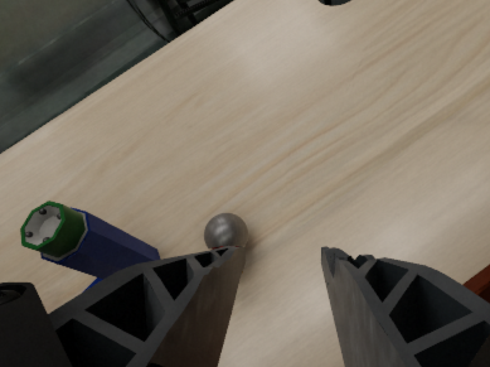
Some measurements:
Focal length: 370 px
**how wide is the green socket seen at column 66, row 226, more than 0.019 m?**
yes

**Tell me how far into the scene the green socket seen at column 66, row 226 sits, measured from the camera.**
The camera is 21.9 cm from the green socket seen at column 66, row 226.

